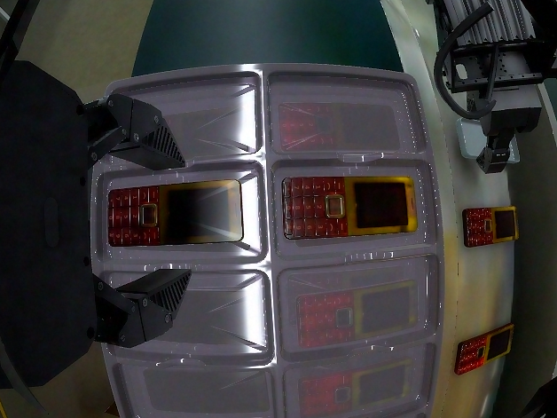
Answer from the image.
- how far the surface at (x=461, y=211) from the surface at (x=550, y=137)
[cm]
= 39.0
- I need to know if the surface at (x=521, y=101) is closer than 7 centimetres to the camera. Return a boolean.
= False
- Is the gap between the camera and the red phone at (x=222, y=208) smaller than 10 centimetres? Return a boolean.
= False
- What's the distance to the surface at (x=97, y=416) from the camera position, in cm?
= 47.8
- Estimate the distance between the camera and the surface at (x=35, y=268). [cm]
= 4.5
- Please report the distance between the lens and the surface at (x=550, y=137). [cm]
= 36.5
